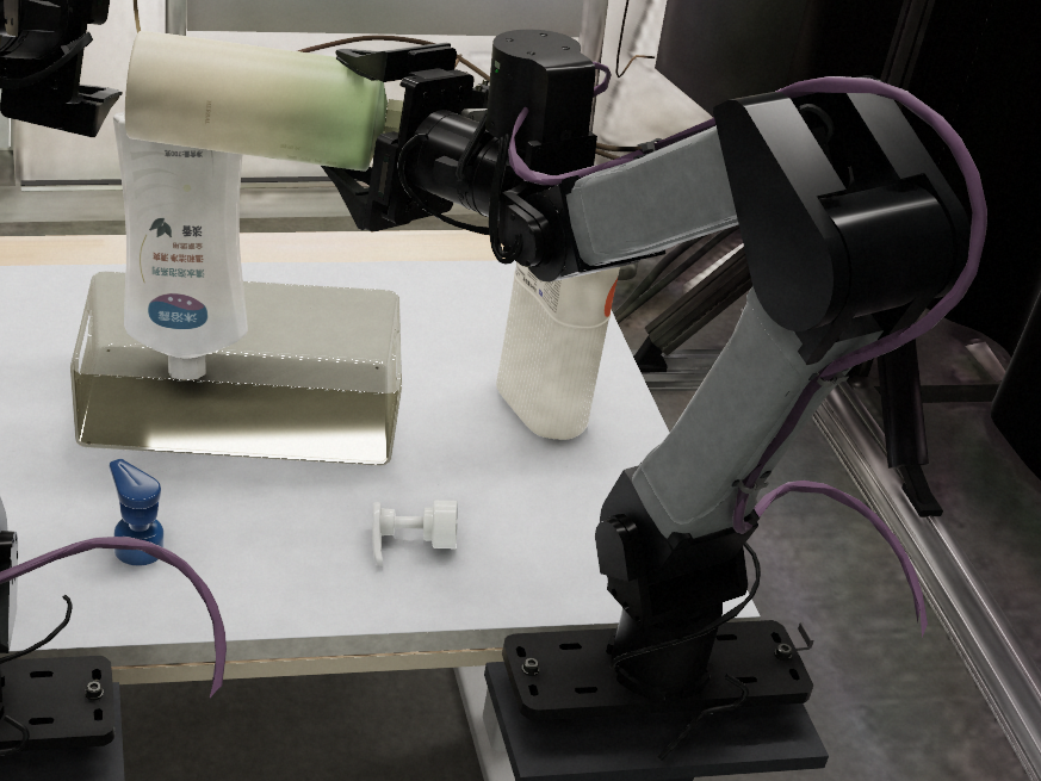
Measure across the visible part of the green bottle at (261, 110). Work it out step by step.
Actual span ≈ 7.7 cm
Endpoints: (256, 156), (270, 47)
Apparent span = √((270 - 256)² + (156 - 47)²) = 110 px
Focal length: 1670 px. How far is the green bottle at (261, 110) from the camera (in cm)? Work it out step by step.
Depth = focal length · actual span / apparent span = 1670 · 7.7 / 110 = 116.9 cm
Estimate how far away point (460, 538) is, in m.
1.278
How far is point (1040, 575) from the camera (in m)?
2.208
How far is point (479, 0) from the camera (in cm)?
280.2
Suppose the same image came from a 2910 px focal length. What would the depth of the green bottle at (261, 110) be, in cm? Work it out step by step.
Depth = focal length · actual span / apparent span = 2910 · 7.7 / 110 = 203.7 cm
